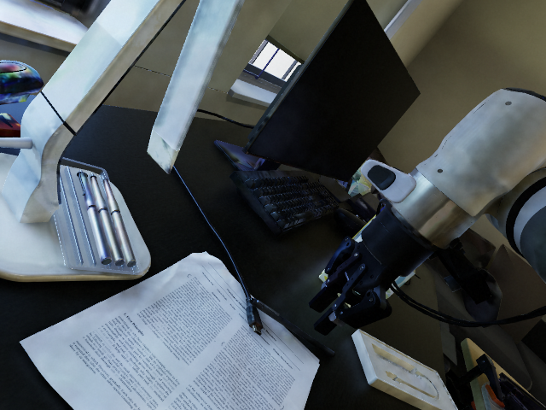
Tell me the distance from the viewpoint to the black hdmi cable at (250, 310). Measure in inches. Answer in JSON.
=> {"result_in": 19.3}
Depth of point (216, 87) from the viewer in inches? Answer in JSON.
=> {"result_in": 46.3}
does the camera sit more than 9 in from point (161, 293)
Answer in JSON.
=> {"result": true}
